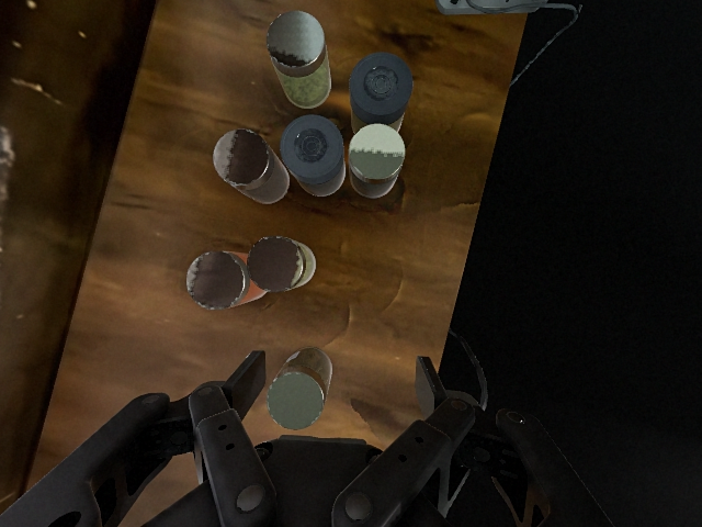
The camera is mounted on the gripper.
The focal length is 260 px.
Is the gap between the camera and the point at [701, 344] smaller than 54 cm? No
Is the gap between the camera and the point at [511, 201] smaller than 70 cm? No
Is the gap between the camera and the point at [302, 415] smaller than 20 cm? No
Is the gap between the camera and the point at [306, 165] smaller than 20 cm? No
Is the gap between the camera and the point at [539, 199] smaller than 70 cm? No
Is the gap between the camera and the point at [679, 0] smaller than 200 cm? Yes
